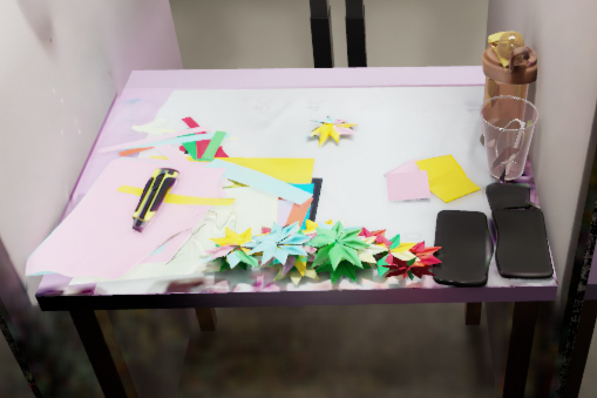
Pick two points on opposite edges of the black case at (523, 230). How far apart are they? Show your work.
True size ≈ 8.3 cm
Edge pixels: (496, 234), (545, 227)
Apparent size = √((545 − 496)² + (234 − 227)²) = 49 px
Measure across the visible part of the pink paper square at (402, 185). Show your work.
True size ≈ 7.1 cm
Edge pixels: (387, 187), (428, 183)
Apparent size = √((428 − 387)² + (187 − 183)²) = 41 px
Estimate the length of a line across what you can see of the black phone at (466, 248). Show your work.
True size ≈ 9.4 cm
Edge pixels: (434, 245), (493, 251)
Apparent size = √((493 − 434)² + (251 − 245)²) = 59 px
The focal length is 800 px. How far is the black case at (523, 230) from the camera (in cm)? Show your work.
Distance from the camera = focal length × true size ÷ apparent size = 800 × 8.3 ÷ 49 = 135.5 cm
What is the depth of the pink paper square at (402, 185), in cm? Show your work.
Distance from the camera = focal length × true size ÷ apparent size = 800 × 7.1 ÷ 41 = 138.5 cm
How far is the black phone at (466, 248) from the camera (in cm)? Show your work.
Distance from the camera = focal length × true size ÷ apparent size = 800 × 9.4 ÷ 59 = 127.5 cm
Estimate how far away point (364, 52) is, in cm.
221.8
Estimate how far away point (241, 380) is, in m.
2.029
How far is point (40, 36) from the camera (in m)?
1.259
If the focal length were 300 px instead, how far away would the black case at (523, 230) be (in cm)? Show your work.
Distance from the camera = focal length × true size ÷ apparent size = 300 × 8.3 ÷ 49 = 50.8 cm
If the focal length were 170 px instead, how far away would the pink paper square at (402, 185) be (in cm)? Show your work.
Distance from the camera = focal length × true size ÷ apparent size = 170 × 7.1 ÷ 41 = 29.4 cm
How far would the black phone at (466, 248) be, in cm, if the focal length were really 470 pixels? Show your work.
Distance from the camera = focal length × true size ÷ apparent size = 470 × 9.4 ÷ 59 = 74.9 cm
